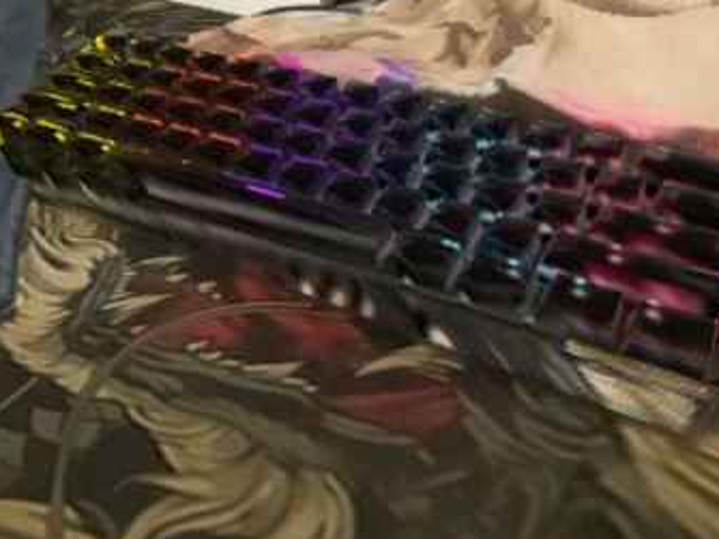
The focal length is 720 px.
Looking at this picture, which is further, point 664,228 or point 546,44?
point 546,44

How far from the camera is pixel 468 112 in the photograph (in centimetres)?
30.3

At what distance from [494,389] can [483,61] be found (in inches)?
5.37

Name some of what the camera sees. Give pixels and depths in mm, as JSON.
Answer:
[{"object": "black backlit keyboard", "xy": [488, 275], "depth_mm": 232}]

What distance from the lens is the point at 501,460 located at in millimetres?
220

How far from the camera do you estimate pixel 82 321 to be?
24.5cm

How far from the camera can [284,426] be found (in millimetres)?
220

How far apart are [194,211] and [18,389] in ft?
0.30

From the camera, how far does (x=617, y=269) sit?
236 millimetres

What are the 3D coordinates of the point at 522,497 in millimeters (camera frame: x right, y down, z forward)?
(41, 62, 212)

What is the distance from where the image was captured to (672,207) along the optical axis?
25.9 cm

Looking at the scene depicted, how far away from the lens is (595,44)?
307 mm

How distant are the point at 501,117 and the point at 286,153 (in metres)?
0.08

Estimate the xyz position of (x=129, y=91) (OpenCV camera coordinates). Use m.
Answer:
(-0.105, -0.081, 0.308)

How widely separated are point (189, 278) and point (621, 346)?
14.3 cm

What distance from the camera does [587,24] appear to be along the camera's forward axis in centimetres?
30.9
